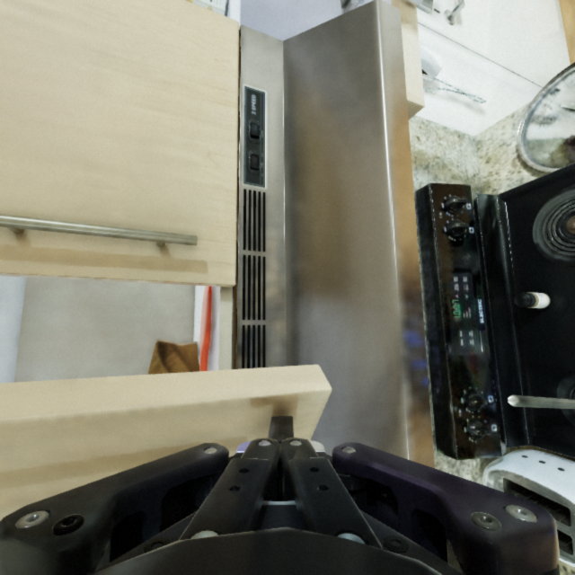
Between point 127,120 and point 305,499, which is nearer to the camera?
point 305,499

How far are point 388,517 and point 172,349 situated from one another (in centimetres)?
50.8

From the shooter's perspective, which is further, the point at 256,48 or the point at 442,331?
the point at 442,331

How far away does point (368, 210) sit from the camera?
0.32 m

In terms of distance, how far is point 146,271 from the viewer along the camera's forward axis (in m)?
0.33

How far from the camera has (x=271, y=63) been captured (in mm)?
439

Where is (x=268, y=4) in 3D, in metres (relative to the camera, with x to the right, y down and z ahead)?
(-0.040, -0.590, 0.627)

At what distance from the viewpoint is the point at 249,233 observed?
38.9cm

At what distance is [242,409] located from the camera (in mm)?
142

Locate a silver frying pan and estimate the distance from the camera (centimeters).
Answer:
(519, 402), 79.5 centimeters

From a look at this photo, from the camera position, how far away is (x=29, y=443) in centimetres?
11.3

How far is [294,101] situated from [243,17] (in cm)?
41.3

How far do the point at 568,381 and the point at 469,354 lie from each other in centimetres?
24.9

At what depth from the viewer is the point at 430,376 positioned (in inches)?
33.37

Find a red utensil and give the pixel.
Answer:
[205, 310]

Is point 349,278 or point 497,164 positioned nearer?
point 349,278

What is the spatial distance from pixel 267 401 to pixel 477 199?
1.04 meters

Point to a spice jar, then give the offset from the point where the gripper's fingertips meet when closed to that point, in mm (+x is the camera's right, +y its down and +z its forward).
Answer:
(544, 299), offset (694, -42, 660)

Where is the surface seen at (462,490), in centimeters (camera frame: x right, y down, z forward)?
(4.5, 5.2, 7.8)

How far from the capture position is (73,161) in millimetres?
320
